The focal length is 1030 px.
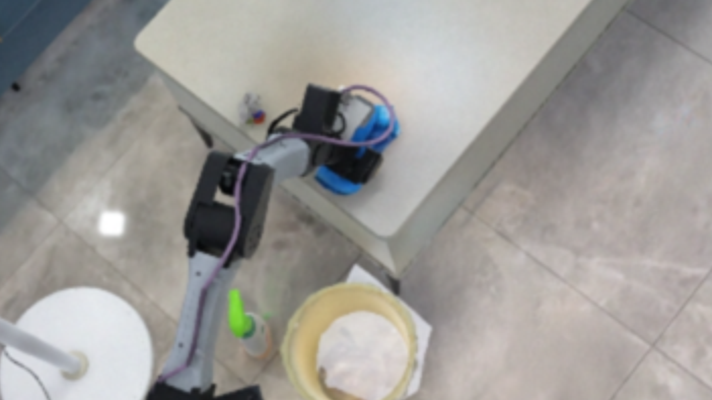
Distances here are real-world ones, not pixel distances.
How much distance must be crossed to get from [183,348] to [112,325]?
92.3 cm

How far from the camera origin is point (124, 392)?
7.258ft

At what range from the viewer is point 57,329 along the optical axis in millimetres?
2273

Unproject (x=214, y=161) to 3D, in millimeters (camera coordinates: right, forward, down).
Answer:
(-190, 1376, -51)

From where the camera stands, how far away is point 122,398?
2209mm

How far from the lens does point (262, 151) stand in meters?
1.452

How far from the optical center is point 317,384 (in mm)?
2098

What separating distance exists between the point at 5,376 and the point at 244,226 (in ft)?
3.799

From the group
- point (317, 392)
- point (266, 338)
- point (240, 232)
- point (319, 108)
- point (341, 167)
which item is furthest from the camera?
point (266, 338)

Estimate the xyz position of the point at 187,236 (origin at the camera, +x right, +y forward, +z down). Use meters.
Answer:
(-0.226, 1.381, 0.049)

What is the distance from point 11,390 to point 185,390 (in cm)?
100.7

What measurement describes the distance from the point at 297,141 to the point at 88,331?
3.146ft

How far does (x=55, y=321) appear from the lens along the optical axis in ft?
7.484

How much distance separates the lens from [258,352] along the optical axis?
7.091ft

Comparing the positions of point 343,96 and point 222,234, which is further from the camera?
point 343,96

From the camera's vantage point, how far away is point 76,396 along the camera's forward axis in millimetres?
2217

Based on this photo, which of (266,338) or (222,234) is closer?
(222,234)

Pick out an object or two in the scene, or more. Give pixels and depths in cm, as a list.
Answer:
- white pedestal fan [112, 354]: 224.0 cm
- green-topped spray bottle [256, 342]: 212.1 cm
- cream waste bin [303, 323]: 198.7 cm
